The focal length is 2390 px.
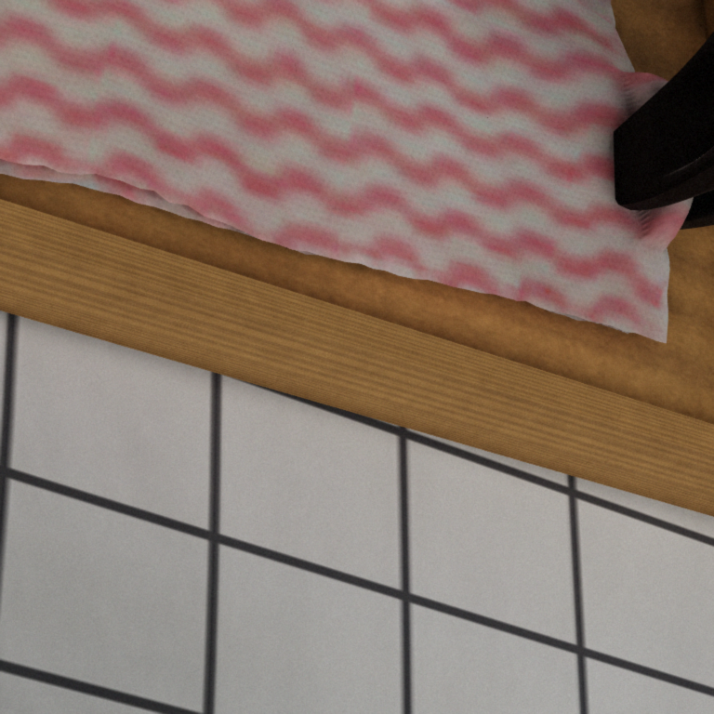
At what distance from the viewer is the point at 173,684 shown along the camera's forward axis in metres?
0.458

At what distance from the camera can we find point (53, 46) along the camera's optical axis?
0.487 m

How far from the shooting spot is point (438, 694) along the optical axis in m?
0.496

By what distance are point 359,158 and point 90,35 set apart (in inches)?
2.69

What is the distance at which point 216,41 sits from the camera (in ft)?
1.690

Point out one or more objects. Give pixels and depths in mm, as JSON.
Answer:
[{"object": "wooden tray wall", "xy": [47, 248], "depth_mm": 452}]

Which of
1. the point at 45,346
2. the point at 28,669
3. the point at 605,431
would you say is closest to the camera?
the point at 28,669

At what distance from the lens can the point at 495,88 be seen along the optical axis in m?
0.566

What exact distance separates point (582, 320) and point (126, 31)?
13.1 cm

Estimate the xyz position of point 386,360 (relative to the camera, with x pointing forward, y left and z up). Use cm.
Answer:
(49.5, -0.6, -0.1)

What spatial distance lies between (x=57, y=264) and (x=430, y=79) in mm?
131

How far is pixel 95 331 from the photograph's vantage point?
0.480 meters

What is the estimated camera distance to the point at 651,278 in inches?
22.42

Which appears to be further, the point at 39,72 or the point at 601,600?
the point at 601,600

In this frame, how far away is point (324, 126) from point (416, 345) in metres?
0.058

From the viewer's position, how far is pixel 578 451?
0.537 meters

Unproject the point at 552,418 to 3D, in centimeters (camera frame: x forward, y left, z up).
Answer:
(52.2, -4.3, -1.3)

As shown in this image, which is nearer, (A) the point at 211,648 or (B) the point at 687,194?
(A) the point at 211,648
